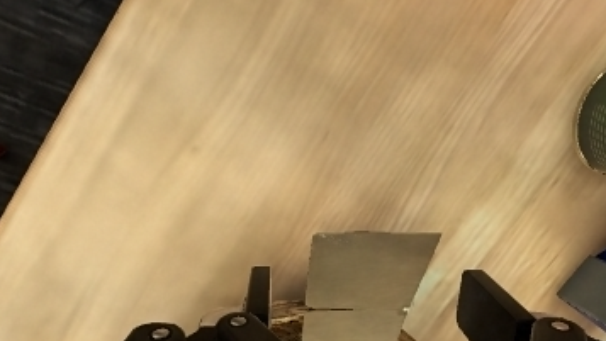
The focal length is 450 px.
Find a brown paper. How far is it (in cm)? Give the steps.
Pixel: (338, 290)
Opposite edges: (305, 301), (407, 313)
Size in the image = sqrt((407 - 305)^2 + (313 - 301)^2) = 103 px
Actual size ≈ 4.4 cm
Depth = focal length * actual size / size in the image = 450 * 4.4 / 103 = 19.2 cm
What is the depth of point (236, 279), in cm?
24.8
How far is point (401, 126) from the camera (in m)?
0.239
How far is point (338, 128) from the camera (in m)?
0.233
